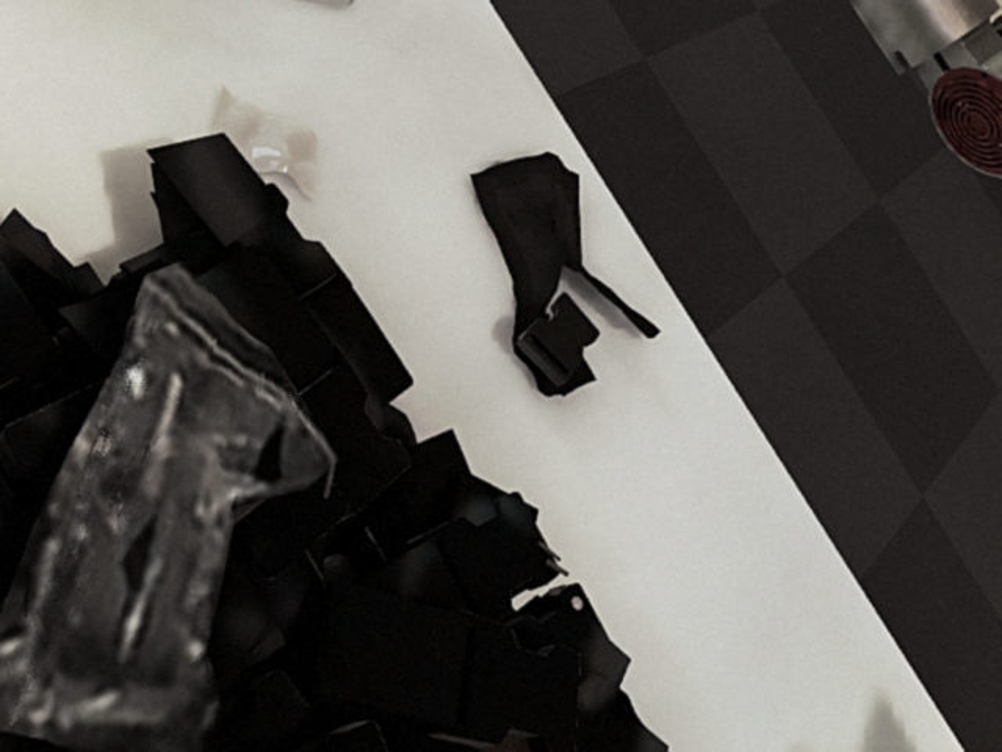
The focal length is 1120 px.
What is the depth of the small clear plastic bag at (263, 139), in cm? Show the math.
Real size ≈ 5.7 cm
Edges: (214, 116), (314, 164)
Apparent size = √((314 - 214)² + (164 - 116)²) = 111 px
Depth = focal length × real size / apparent size = 1120 × 5.7 / 111 = 57.5 cm
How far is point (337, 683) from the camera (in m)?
0.383
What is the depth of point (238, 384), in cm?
34.3
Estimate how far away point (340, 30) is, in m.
0.630
